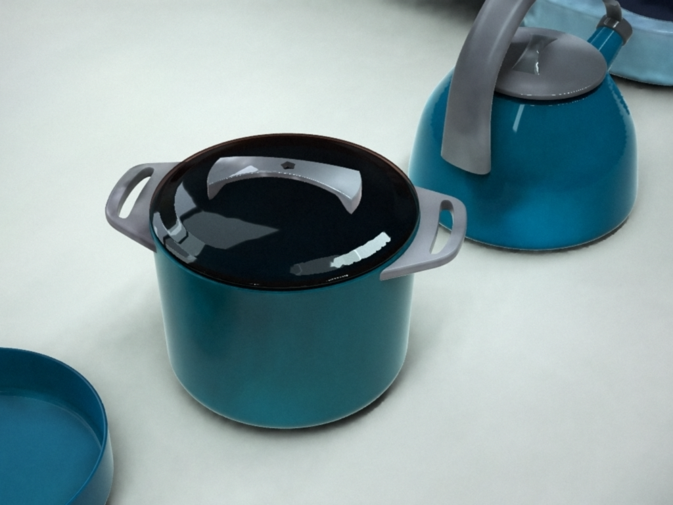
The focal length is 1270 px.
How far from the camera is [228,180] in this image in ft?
1.679

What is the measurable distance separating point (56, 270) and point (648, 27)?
0.369 metres

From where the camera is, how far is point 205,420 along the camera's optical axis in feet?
1.774

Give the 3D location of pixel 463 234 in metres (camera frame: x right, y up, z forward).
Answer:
(0.051, 0.007, 0.509)

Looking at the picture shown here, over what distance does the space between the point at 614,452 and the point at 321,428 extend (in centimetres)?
12.3

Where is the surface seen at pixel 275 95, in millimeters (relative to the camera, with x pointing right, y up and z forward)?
(-37, 95, 765)

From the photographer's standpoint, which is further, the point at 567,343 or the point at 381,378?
the point at 567,343

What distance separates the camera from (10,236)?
64.7 centimetres

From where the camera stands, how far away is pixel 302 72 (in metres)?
0.788

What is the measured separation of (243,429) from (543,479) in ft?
0.415

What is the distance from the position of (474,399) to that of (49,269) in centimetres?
22.1

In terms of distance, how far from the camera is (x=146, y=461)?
0.521m

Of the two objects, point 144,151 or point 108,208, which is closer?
point 108,208

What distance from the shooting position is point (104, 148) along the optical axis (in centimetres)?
71.5

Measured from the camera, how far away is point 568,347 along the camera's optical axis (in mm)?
580

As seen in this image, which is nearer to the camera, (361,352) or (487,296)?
(361,352)

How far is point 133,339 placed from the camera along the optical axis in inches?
22.94
